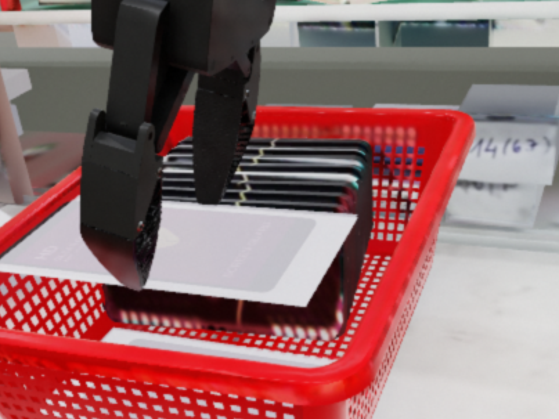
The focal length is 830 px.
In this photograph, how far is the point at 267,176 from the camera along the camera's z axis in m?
0.56

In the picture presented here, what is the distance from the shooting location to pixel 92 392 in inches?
15.62

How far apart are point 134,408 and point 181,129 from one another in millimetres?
295

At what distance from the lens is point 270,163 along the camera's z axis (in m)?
0.58

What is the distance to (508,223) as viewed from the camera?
0.64 metres

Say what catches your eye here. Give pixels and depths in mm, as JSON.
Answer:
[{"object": "red basket", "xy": [385, 310], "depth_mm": 362}, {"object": "flat package", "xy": [238, 259], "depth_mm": 412}]

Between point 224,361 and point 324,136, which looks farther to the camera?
point 324,136

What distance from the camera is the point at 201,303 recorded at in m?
0.53

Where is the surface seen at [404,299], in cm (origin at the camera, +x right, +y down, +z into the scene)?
(5.8, 4.1, 38.0)

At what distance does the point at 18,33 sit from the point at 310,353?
0.73 meters

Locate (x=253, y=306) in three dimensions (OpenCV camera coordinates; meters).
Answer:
(-0.016, 0.061, 0.521)

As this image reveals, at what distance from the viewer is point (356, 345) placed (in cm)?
34.1

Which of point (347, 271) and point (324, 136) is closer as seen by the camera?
point (347, 271)

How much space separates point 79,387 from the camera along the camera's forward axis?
15.67 inches

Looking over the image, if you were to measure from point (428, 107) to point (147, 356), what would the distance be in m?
0.48

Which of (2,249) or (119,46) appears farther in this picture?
(2,249)

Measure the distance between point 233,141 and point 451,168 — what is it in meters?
0.13

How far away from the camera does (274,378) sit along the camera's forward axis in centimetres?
32.7
